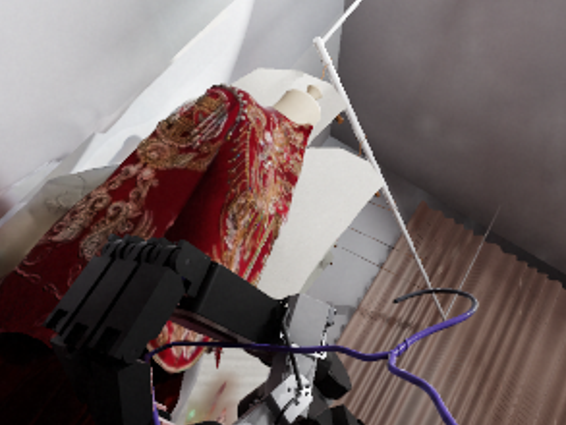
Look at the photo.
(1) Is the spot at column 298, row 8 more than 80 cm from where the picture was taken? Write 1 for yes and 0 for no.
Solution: 1
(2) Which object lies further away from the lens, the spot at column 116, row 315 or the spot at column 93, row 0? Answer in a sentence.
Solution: The spot at column 93, row 0 is deeper.
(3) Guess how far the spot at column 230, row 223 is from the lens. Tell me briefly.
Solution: 63.3 cm.
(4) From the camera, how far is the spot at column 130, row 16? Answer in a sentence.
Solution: That's 75.0 cm.
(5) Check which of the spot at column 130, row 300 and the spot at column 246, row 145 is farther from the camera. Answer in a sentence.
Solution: The spot at column 246, row 145, it's more distant.
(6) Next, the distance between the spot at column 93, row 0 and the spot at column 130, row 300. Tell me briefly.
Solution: Around 61.6 cm.
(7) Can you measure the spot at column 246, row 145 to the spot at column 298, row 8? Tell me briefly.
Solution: About 144.2 cm.
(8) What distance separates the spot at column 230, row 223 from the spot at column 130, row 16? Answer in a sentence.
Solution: The distance is about 45.7 cm.
